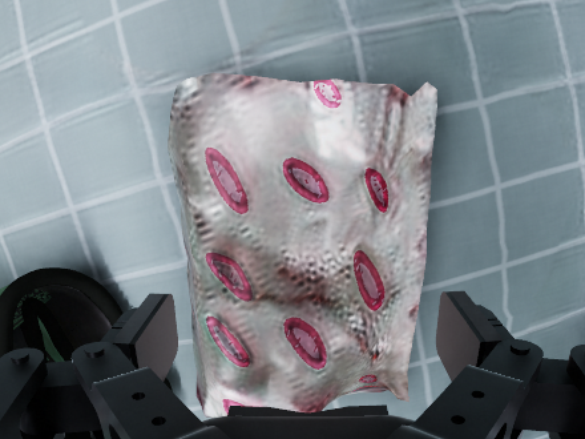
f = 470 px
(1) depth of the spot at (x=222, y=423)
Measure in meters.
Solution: 0.081 m
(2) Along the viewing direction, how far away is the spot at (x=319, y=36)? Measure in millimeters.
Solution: 185 mm
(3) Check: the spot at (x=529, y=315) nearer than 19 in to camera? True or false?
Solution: True
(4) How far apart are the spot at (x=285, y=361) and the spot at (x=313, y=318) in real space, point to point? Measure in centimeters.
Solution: 2.2 cm
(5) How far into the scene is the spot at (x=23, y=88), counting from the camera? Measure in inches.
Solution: 7.5 in
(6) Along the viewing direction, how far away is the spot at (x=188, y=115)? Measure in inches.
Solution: 6.5 in
